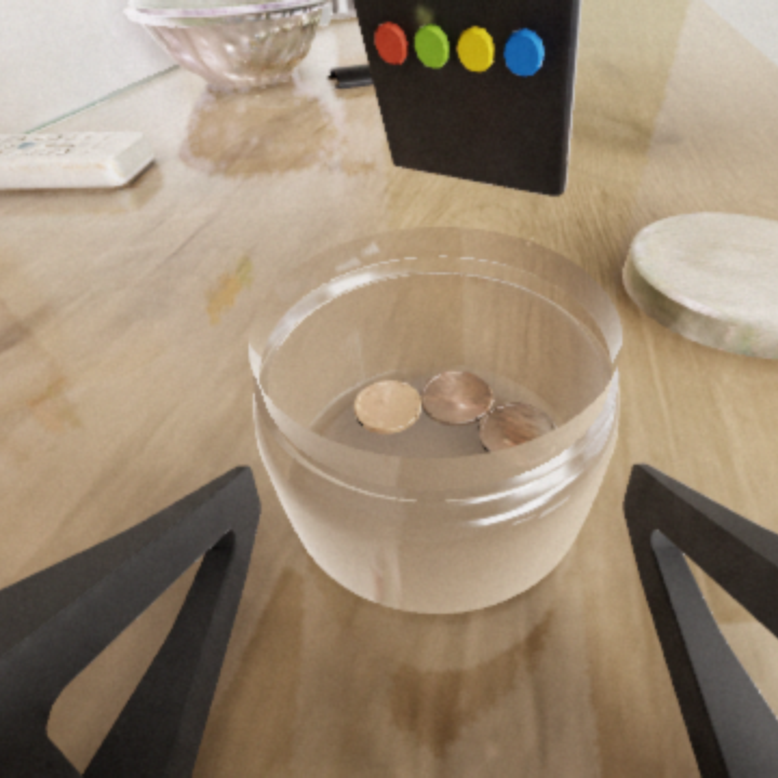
How much distance separates the camera from the glass dish @ (240, 37), in centimetres?
Answer:
About 40.5 centimetres
Which has more distance from the camera: the white remote control @ (61, 156) or the coin @ (470, 396)?
Answer:
The white remote control
Determine the physical width of the coin @ (470, 396). Report lengths in centimetres.
Answer:
About 2.4 centimetres
